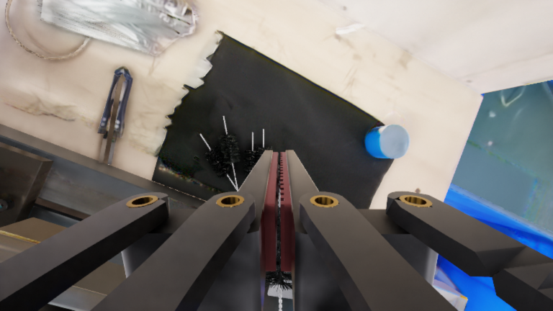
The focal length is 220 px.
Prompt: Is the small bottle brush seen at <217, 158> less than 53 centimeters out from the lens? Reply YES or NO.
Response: YES

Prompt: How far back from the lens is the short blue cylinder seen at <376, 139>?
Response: 31.2 centimeters

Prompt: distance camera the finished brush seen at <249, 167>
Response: 29.8 centimeters

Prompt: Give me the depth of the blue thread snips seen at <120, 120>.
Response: 28.2 centimeters

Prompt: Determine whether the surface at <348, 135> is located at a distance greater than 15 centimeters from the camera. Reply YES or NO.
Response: YES

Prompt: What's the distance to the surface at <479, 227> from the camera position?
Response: 3.6 centimeters

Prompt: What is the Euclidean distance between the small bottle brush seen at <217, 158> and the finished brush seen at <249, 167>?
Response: 4.6 centimeters

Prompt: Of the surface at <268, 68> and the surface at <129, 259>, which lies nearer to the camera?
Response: the surface at <129, 259>

